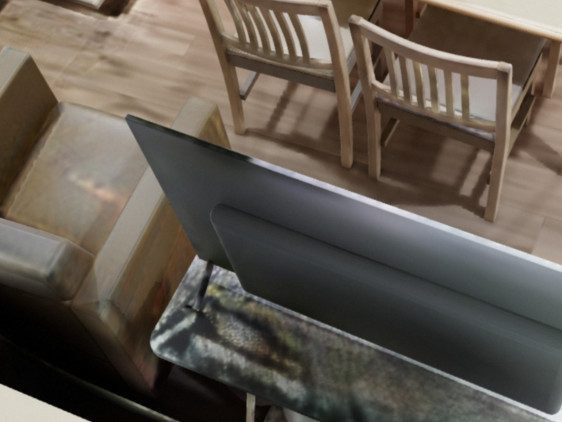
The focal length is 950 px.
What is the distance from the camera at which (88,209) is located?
296.6cm

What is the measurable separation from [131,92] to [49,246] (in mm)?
1409

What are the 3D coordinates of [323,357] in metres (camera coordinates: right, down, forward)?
(0.102, 0.354, 2.281)

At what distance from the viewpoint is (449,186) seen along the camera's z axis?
3320mm

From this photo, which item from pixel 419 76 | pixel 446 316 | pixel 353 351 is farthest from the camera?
pixel 419 76

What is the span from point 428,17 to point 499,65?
691mm

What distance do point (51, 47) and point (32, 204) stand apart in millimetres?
1117

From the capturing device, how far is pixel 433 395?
219.6 cm

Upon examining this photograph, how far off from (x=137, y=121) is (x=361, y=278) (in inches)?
21.00

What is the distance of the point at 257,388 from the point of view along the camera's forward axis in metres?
2.257

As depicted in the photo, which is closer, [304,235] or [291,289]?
[304,235]

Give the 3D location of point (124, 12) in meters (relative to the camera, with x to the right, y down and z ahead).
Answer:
(-0.652, -0.823, 3.960)

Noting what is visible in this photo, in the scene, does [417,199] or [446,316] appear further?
[417,199]

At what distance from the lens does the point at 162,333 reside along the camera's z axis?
2.366 meters

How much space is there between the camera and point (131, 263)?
2582 mm

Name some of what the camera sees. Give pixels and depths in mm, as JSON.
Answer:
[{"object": "dining chair", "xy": [315, 14], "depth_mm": 2757}]

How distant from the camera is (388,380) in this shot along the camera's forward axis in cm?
222.9

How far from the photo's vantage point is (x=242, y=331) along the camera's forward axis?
7.687ft
